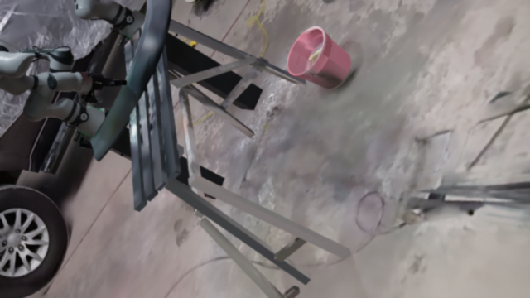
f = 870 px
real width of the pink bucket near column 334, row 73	33 cm
